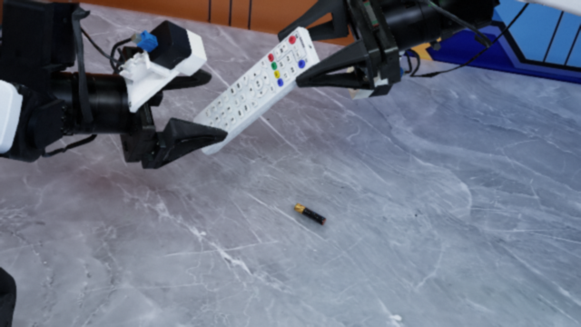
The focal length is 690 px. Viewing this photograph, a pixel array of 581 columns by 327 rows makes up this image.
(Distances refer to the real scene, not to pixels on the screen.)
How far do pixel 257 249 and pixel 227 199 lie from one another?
3.66 inches

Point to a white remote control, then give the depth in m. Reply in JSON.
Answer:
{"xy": [240, 98], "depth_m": 0.749}

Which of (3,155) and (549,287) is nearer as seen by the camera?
(3,155)

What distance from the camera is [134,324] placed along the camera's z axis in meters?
0.73

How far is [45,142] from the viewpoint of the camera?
0.59 m

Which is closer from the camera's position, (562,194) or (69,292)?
(69,292)

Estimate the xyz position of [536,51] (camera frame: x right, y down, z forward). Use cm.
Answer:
(43.0, -19.6, 121.0)

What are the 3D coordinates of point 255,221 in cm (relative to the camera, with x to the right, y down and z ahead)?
(-4.4, 7.2, 86.4)

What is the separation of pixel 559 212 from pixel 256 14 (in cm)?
61.9

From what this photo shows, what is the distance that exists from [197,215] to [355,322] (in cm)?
23.9

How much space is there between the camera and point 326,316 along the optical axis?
2.498 feet

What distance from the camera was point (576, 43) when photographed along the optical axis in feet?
3.91

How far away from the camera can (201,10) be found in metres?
1.25

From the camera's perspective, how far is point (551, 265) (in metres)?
0.86

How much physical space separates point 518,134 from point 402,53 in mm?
397

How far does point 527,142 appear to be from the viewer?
1053 millimetres

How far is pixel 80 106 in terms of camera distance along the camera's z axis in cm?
64.6

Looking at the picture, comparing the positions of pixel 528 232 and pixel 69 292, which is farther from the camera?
pixel 528 232
